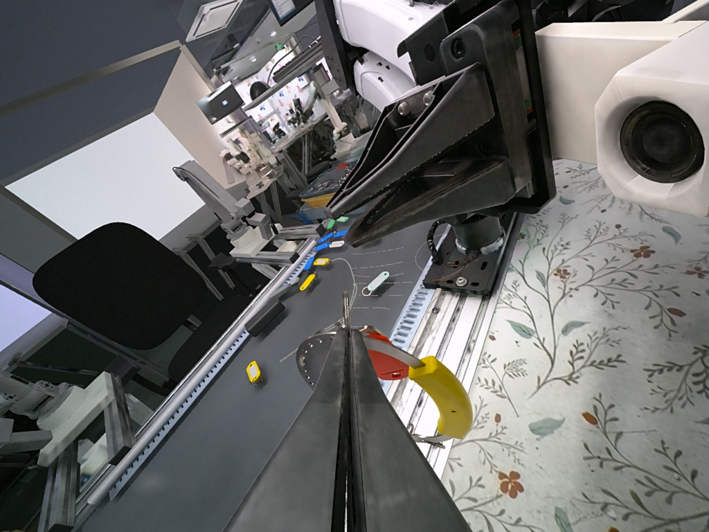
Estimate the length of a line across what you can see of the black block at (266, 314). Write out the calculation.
Real size ≈ 9.0 cm
Opposite edges: (247, 332), (280, 302)
Size in pixels = √((280 - 247)² + (332 - 302)²) = 45 px
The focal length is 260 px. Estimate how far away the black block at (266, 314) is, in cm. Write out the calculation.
Distance from the camera = focal length × real size / size in pixels = 260 × 9.0 / 45 = 52.0 cm
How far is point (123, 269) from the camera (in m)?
1.221
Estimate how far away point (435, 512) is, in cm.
4.3
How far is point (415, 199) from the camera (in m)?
0.124
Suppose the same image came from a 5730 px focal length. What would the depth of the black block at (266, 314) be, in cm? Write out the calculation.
Distance from the camera = focal length × real size / size in pixels = 5730 × 9.0 / 45 = 1146.0 cm
